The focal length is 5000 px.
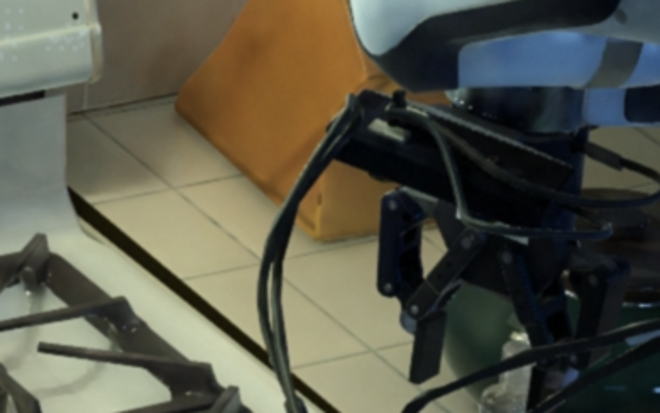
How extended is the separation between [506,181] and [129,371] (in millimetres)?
583

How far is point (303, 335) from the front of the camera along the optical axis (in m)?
3.055

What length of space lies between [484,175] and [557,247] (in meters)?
0.106

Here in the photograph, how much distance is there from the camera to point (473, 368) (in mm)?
2940

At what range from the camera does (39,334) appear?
3.109 metres

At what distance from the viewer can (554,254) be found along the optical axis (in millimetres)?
2619

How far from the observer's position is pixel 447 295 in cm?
269.0

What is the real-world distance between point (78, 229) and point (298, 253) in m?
0.146

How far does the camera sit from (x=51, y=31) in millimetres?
3104

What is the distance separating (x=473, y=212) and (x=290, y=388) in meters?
0.227

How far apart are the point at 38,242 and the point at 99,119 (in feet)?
0.713

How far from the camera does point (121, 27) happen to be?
330.0 centimetres

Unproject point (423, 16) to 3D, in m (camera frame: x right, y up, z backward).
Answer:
(0.045, 0.092, -2.415)

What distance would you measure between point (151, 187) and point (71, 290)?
143 millimetres

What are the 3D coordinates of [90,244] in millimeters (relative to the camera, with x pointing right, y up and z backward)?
(-152, -24, -3173)

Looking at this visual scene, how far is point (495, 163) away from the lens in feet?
8.302

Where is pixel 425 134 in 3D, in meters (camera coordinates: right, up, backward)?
(0.049, 0.037, -2.554)

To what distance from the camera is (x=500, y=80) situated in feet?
8.087
